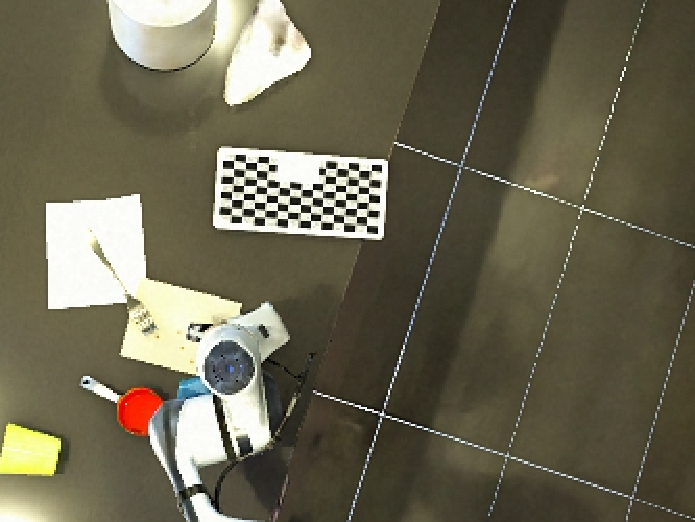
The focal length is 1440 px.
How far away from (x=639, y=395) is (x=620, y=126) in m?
0.635

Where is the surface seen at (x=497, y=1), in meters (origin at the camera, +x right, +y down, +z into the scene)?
(0.353, -0.610, 3.415)

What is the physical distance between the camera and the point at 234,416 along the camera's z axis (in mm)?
1935

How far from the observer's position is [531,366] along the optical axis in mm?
3263

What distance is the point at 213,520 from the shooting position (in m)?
1.865

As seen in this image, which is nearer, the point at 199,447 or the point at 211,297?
the point at 199,447

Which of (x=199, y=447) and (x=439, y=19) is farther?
(x=439, y=19)

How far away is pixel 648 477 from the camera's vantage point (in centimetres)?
324.4

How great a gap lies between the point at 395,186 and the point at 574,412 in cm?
65.8

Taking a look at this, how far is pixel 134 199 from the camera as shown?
230.8 cm

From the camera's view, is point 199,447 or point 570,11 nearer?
point 199,447

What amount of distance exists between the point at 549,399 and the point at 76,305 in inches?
53.11

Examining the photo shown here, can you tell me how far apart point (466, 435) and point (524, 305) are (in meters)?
0.328

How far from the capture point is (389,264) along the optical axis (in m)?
3.271

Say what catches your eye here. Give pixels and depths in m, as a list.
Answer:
- white cylinder [161,13]: 2.144 m
- checkerboard sheet [316,188]: 2.325 m

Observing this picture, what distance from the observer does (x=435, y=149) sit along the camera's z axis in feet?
10.933

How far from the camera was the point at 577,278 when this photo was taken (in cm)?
331.2

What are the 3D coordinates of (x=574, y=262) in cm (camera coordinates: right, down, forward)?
(52.5, 0.3, 331.9)
